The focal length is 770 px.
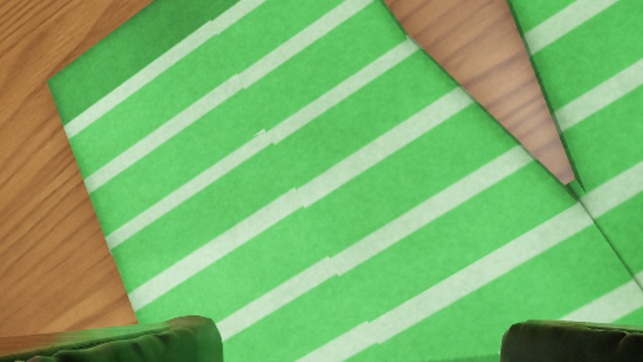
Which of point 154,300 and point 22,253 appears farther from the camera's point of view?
point 22,253

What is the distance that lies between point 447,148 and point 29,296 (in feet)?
0.56

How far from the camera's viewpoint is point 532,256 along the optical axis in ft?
0.73

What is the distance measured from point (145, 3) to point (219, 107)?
0.06 metres

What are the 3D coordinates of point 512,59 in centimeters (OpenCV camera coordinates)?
(6.0, -3.8, 24.3)

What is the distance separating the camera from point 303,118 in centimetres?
26.0

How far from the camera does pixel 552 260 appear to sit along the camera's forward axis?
0.720ft

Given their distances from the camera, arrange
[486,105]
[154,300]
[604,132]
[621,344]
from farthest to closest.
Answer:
[154,300] > [486,105] > [604,132] > [621,344]

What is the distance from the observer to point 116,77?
0.29 meters

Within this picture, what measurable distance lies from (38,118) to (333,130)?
13.3 cm

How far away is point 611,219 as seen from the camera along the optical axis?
0.22m

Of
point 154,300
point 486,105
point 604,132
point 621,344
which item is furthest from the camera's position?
point 154,300

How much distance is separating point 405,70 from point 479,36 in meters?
0.03

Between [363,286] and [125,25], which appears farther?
[125,25]

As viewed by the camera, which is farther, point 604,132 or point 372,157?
point 372,157

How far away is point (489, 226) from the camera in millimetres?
228

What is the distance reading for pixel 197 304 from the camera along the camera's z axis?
10.17 inches

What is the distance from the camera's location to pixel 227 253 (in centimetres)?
25.8

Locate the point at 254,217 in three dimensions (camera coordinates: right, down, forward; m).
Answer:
(-0.023, 0.012, 0.258)

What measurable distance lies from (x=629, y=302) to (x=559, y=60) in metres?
0.07

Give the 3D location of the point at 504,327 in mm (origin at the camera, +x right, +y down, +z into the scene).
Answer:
(52, 42, 220)

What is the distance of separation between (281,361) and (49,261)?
0.355 ft

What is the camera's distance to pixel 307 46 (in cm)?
26.6
